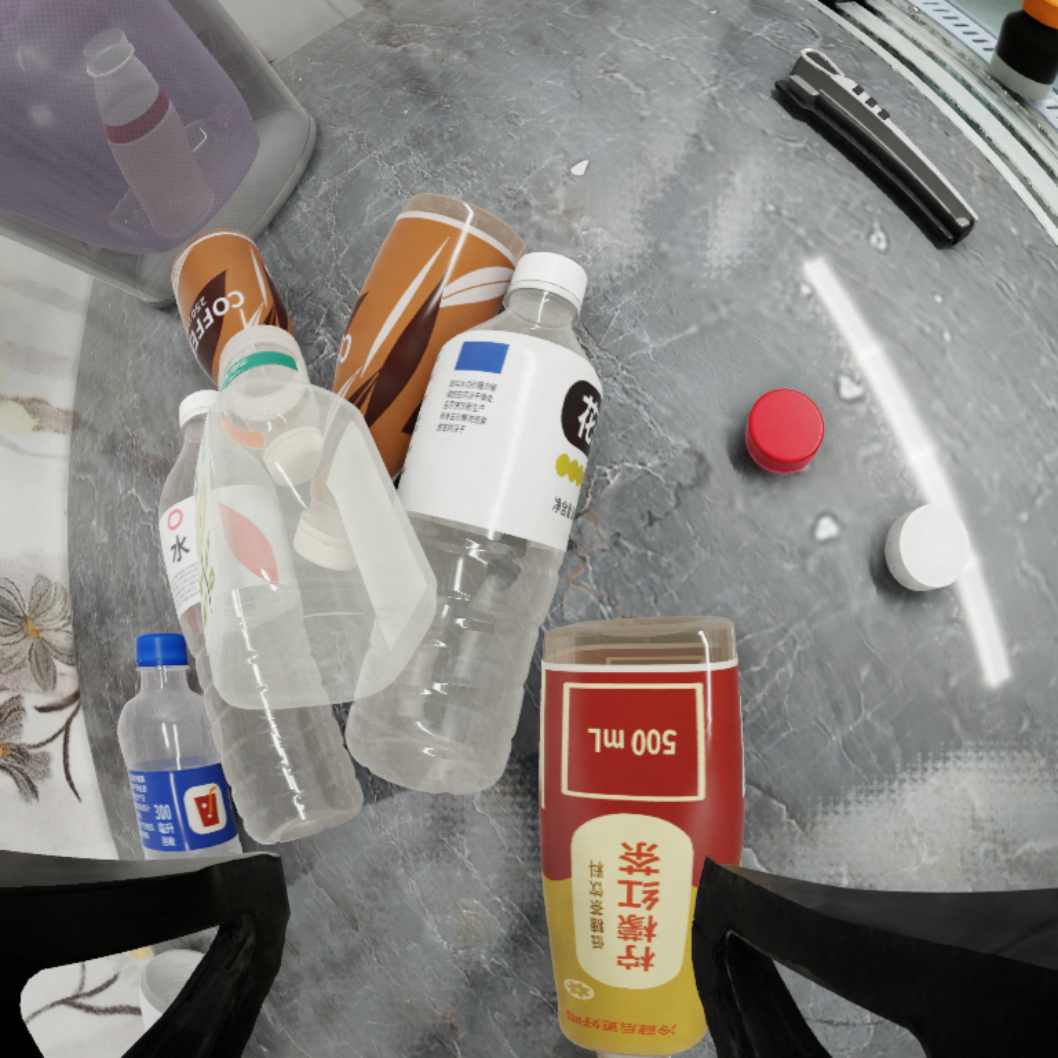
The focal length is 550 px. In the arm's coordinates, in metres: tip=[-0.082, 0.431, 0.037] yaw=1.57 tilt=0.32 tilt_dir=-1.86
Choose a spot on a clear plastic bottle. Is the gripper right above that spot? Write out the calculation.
Clear plastic bottle: at (478, 531)
Going straight down, the gripper lands at: (577, 799)
Gap right in the picture ~ -0.032 m
Gap up in the picture ~ 0.077 m
Picture right, in the arm's axes = (cos(yaw), sin(yaw)) = (cos(1.57), sin(1.57)) = (0.001, 1.000)
Picture up, in the arm's axes = (-sin(yaw), cos(yaw)) = (-1.000, 0.001)
Move = gap right * picture right + gap up * picture up = -0.032 * (0.001, 1.000) + 0.077 * (-1.000, 0.001) = (-0.077, -0.032) m
Target = tip + move = (-0.082, 0.431) + (-0.077, -0.032) = (-0.159, 0.399) m
Length of the move = sqrt((-0.077)**2 + (-0.032)**2) = 0.083 m
Lined up (within 0.02 m)? 0.083 >= 0.02, so no
